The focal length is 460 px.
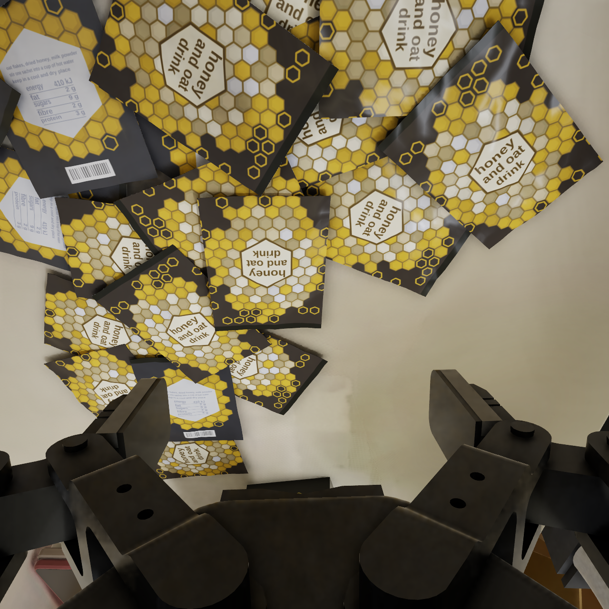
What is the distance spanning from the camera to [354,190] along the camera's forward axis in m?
0.266

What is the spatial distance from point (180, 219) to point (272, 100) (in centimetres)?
8.9

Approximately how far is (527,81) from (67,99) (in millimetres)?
235

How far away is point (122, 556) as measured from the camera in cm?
6.4

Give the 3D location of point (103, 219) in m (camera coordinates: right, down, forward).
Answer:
(-0.122, -0.052, 0.279)

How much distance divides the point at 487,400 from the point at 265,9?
0.197 m

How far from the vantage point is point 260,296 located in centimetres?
30.1

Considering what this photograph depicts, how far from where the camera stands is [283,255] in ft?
0.927

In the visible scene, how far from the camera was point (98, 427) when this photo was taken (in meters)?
0.121

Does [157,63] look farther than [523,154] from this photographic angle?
No

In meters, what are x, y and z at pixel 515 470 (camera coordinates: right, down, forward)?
(0.038, 0.030, 0.082)

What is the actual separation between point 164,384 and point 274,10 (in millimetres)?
178

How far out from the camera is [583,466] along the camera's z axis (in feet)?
0.325

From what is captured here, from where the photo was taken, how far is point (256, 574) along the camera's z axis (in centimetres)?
6.8

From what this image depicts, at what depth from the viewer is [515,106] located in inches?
9.11

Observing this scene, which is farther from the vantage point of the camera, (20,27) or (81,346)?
(81,346)

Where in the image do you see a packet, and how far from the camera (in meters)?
(502, 131), 0.236 meters

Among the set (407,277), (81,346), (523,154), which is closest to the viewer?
(523,154)
